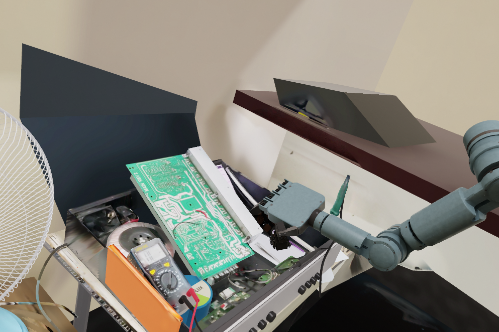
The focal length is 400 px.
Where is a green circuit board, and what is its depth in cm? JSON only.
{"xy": [209, 210], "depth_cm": 87.0}
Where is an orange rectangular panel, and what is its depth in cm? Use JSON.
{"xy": [136, 290], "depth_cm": 67.0}
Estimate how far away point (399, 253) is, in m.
0.749
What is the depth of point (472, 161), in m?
0.685
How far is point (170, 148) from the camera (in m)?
1.100
